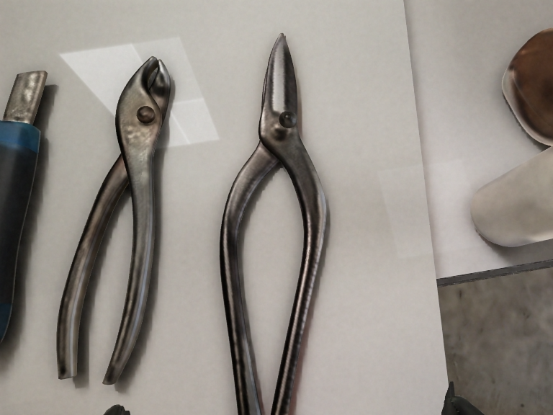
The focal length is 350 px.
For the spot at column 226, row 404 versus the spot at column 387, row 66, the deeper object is the spot at column 387, row 66.
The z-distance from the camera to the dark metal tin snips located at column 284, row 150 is 0.220 metres.
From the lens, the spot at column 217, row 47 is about 0.251 metres away.
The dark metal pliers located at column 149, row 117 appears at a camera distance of 0.222 metres.
